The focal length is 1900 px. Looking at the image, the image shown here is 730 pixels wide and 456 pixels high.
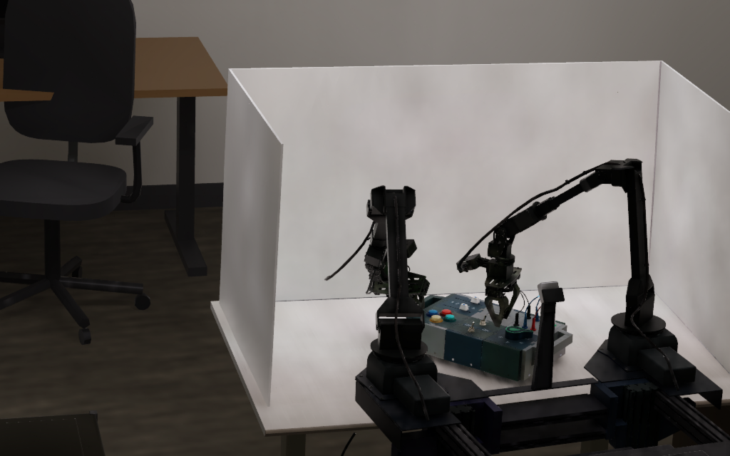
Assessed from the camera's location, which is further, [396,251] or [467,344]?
[467,344]

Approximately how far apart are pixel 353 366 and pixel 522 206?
56.0 centimetres

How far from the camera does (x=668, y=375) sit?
4116 mm

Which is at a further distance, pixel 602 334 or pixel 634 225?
pixel 602 334

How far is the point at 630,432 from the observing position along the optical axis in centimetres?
413.9

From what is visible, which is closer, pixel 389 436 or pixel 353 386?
pixel 389 436

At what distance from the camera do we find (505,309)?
438.7 cm

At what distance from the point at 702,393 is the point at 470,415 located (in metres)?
0.58

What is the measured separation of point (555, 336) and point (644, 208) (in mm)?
454

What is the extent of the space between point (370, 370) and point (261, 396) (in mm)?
346

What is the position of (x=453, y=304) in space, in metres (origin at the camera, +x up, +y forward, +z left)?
(-0.186, 4.628, -0.214)

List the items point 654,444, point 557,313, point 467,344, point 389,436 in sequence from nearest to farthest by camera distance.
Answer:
point 389,436 < point 654,444 < point 467,344 < point 557,313

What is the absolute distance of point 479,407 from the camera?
401.3cm

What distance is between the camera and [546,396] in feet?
14.29

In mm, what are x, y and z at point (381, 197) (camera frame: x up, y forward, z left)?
(66, 4154, -35)

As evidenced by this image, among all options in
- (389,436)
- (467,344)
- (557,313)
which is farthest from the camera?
(557,313)

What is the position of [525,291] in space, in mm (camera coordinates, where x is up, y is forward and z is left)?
(-167, 4970, -418)

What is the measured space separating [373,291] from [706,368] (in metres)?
0.81

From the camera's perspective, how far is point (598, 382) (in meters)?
4.13

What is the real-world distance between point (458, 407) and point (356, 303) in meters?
0.91

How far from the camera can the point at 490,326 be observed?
4.50 meters

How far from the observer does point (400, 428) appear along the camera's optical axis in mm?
3865

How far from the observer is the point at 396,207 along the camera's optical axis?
411.8cm
